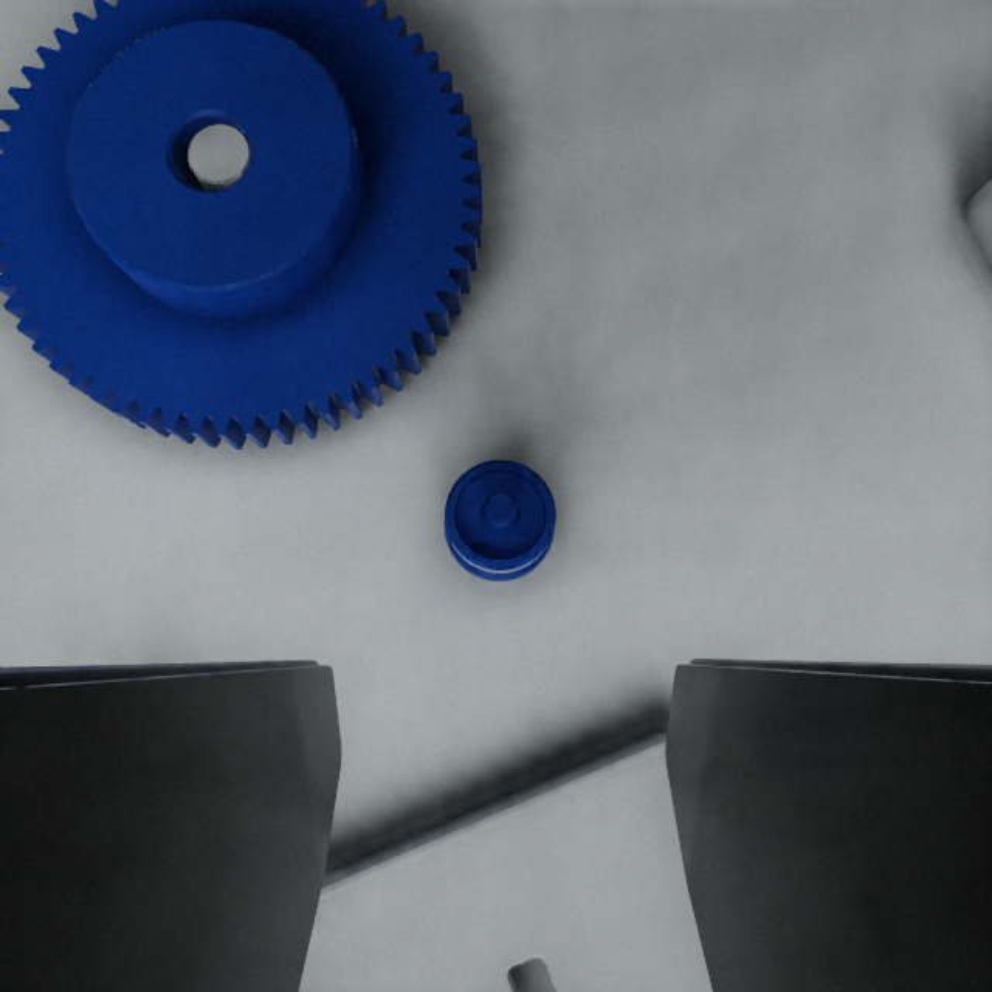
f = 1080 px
Relative to the end effector, the point at (688, 467) falls on the right.
The range from the camera to the point at (724, 464) is 14 cm.
Measured left/right from the fingertips, the point at (724, 464) sits 3 cm to the right.
The distance from the fingertips to the point at (537, 830) is 4 cm.
